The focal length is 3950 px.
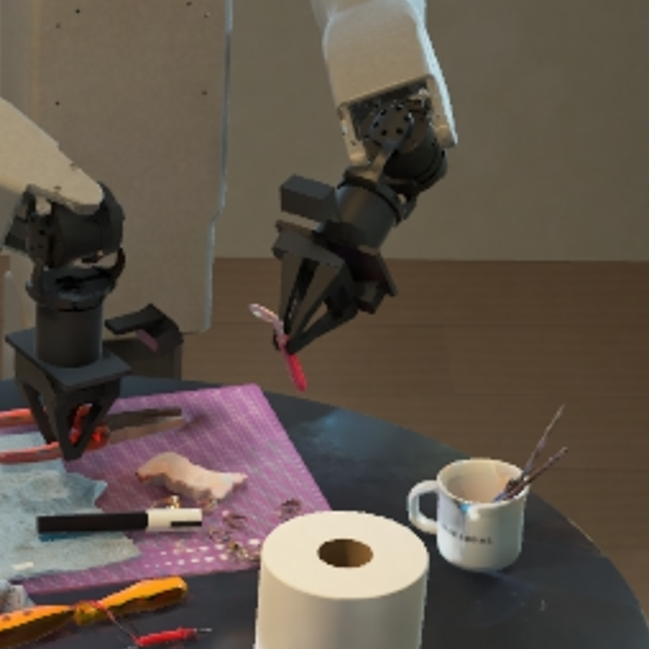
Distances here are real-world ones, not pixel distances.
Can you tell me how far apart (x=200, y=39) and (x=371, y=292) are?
1.083 ft

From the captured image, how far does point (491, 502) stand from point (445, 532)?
0.216 ft

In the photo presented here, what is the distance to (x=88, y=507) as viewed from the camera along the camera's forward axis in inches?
134.52

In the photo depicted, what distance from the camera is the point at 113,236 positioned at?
326.4 cm

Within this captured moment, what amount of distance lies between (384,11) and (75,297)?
428mm

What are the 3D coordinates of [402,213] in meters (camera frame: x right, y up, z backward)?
(0.067, 0.095, -3.404)

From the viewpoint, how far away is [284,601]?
2.91 meters

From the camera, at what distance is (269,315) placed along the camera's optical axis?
332.3cm

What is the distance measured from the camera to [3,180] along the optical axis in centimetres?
322.5

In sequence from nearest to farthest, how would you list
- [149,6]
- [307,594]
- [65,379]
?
[307,594]
[65,379]
[149,6]

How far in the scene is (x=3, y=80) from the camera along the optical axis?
3672mm

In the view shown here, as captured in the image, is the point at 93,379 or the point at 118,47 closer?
the point at 93,379

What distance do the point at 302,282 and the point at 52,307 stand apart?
225 mm

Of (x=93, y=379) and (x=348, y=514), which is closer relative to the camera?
(x=348, y=514)

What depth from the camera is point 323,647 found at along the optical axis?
291.4 cm

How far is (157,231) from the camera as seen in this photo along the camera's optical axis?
364.0cm

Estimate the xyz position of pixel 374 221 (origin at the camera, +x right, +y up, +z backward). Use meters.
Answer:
(0.042, 0.088, -3.379)
